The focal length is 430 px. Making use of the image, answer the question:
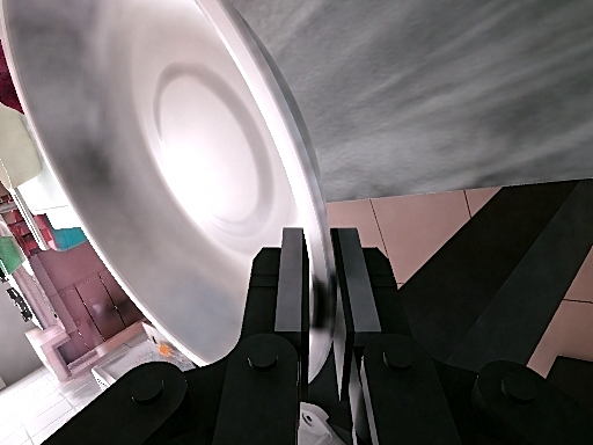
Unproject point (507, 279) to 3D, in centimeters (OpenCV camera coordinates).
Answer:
(28.3, 7.7, 57.0)

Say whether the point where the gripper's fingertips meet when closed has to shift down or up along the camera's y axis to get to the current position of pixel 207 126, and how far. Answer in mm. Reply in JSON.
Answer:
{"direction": "up", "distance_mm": 47}

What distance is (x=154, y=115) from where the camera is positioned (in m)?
0.175

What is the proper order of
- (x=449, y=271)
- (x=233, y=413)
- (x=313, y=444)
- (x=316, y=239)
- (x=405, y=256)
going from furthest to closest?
(x=405, y=256)
(x=449, y=271)
(x=313, y=444)
(x=316, y=239)
(x=233, y=413)

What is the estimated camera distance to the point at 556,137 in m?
0.186

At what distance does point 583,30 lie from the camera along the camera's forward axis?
0.164 m

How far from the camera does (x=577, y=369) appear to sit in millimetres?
1020

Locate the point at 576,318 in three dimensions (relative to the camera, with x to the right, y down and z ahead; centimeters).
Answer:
(66.3, 22.7, 100.8)

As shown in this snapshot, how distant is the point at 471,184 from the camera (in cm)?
22.2

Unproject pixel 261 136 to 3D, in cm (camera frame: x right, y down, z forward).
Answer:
(-1.1, -2.7, 13.5)

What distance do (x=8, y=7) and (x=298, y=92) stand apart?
0.543 ft

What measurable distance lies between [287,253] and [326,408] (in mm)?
383

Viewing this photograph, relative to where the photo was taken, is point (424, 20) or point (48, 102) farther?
point (424, 20)

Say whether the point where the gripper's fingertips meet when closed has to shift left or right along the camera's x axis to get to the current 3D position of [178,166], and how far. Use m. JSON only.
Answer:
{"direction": "left", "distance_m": 0.055}

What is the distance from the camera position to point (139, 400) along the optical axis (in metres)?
0.065

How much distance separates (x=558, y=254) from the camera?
70.2 cm

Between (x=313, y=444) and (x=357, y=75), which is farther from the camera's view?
(x=313, y=444)

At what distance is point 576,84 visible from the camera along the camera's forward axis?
173 mm

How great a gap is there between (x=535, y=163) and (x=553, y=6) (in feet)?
0.215

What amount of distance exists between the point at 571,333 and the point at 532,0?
3.592 feet

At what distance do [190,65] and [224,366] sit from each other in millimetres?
105

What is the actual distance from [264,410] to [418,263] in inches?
49.67

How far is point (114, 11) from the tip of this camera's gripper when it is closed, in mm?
119

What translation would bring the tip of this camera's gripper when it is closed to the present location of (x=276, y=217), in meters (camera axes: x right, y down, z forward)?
(-0.013, -0.015, 0.040)

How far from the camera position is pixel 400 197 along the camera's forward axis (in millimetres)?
1210

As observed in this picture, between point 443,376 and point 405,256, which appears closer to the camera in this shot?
point 443,376

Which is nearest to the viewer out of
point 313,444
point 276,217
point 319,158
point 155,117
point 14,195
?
point 276,217
